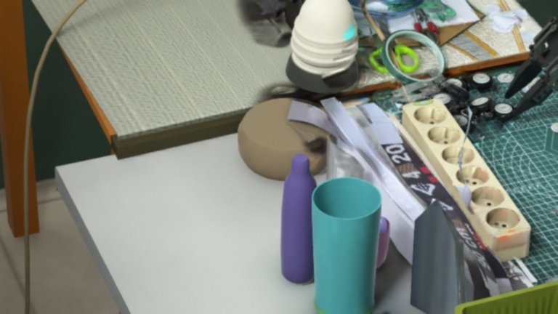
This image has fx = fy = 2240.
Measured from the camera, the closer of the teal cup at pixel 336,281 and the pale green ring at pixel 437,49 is the teal cup.
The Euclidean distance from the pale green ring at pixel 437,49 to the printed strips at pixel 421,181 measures 0.9 ft.
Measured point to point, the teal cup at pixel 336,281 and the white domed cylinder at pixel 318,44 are 1.4 ft apart.
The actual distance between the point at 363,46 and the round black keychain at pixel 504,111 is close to 0.7 ft.
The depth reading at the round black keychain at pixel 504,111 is 9.3 ft.
